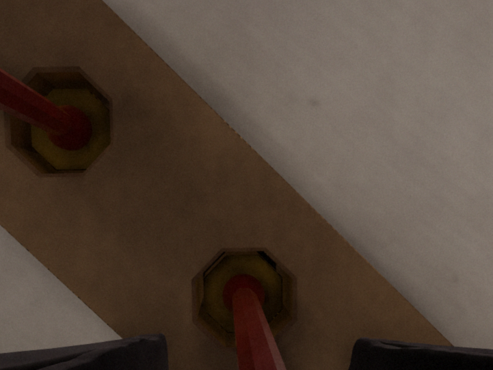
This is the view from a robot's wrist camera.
Q1. Tell me how much farther the gripper must advance to line up with pixel (108, 273).
A1. 0.028 metres

Q2. Where's pixel (179, 249) relative to the claw, left or right?
A2. left

Q3. the thin red rod at (230, 292) less than 0.05 metres from the end effector fingertips
(yes/no)
A3. yes

Q4. which way to nudge the arm for pixel (390, 316), left or right
A4. right

Q5. how much to nudge the hand left or right for pixel (108, 273)
A5. 0.037 metres to the left

Q6. Along the approach direction, how far must the gripper still advance to reach pixel (179, 249)?
A6. 0.031 metres

